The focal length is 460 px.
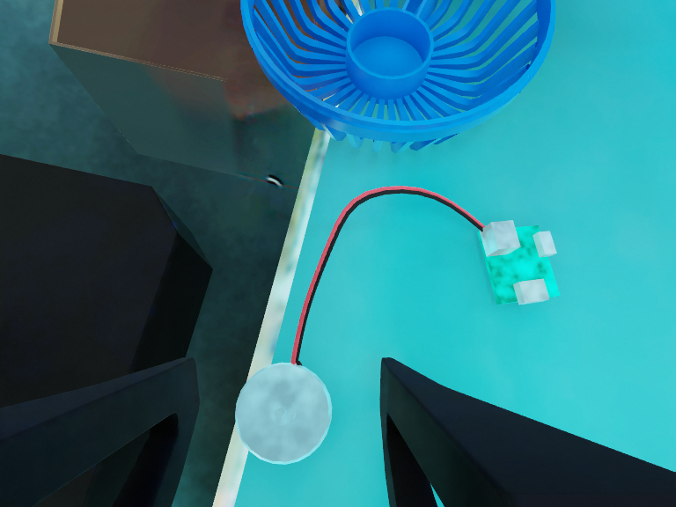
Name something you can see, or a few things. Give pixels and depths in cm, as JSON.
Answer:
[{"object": "blue fan grille", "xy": [365, 54], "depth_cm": 15.7}, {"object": "silver motor", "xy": [296, 421], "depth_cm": 11.3}]

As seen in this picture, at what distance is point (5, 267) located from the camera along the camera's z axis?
0.65 m

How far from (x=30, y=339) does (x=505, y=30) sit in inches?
27.21

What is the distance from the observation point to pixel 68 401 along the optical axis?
68mm

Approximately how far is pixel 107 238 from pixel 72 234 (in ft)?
0.17

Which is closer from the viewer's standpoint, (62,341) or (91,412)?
(91,412)

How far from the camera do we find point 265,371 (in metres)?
0.12

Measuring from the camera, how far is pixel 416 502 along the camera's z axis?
0.09 metres

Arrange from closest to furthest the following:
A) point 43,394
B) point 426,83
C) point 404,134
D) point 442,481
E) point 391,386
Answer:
point 442,481, point 391,386, point 404,134, point 426,83, point 43,394

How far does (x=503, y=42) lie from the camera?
147 mm

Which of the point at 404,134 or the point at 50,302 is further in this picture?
the point at 50,302

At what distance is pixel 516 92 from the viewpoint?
119mm

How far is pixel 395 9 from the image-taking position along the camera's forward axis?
0.487 ft

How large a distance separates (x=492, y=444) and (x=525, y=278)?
0.09 m

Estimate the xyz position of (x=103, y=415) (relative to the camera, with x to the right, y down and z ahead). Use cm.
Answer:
(-3.6, 2.5, 7.1)

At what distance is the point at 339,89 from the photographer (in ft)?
0.50

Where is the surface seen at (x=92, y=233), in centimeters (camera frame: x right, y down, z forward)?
(-35.4, -2.9, 66.4)
